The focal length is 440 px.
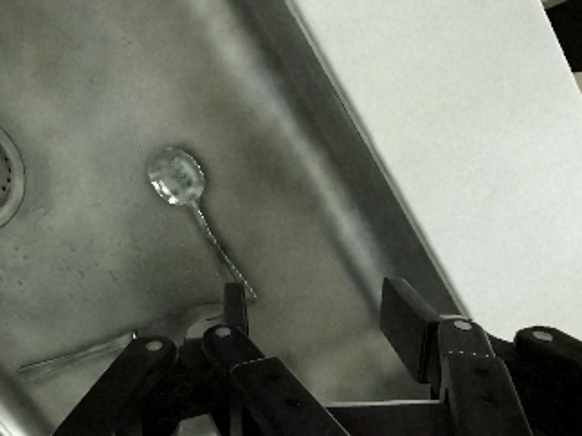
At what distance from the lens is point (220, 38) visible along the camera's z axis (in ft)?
1.12

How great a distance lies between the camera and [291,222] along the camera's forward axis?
0.38m

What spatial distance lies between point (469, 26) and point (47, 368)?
0.43 metres

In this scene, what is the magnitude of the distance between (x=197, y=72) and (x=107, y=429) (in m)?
0.32

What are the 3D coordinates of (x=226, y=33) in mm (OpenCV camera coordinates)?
(-53, -141, 340)

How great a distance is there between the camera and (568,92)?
0.800 ft

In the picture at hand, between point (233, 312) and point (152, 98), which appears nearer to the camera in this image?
point (233, 312)

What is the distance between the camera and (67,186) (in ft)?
1.20

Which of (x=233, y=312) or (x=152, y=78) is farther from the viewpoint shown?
(x=152, y=78)

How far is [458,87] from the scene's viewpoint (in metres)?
0.24

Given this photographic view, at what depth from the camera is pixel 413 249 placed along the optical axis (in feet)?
0.95

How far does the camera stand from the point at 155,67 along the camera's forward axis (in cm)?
34.7

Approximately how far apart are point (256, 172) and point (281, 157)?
24 mm

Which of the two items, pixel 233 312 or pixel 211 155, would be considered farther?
pixel 211 155

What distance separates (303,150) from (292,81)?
0.06 m

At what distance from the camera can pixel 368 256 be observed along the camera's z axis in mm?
381

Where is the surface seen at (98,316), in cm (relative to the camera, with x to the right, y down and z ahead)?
(-18.4, 9.3, 38.9)
